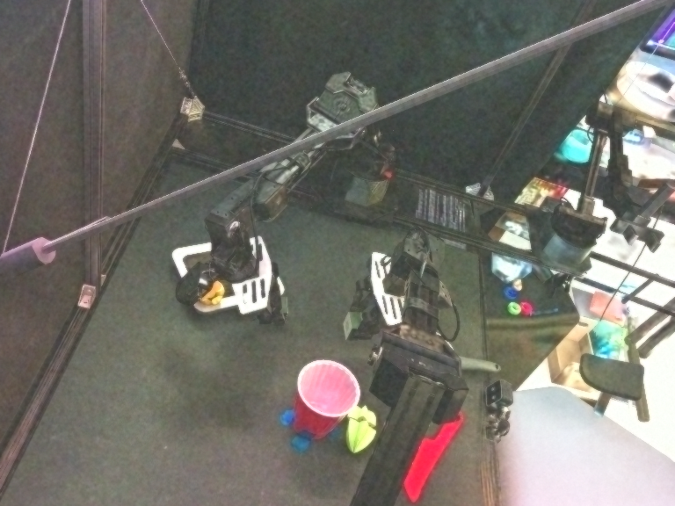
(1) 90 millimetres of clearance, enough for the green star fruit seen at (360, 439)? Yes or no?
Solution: yes
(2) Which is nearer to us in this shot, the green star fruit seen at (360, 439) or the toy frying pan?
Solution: the green star fruit
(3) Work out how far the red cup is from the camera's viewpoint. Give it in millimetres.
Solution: 1051 millimetres
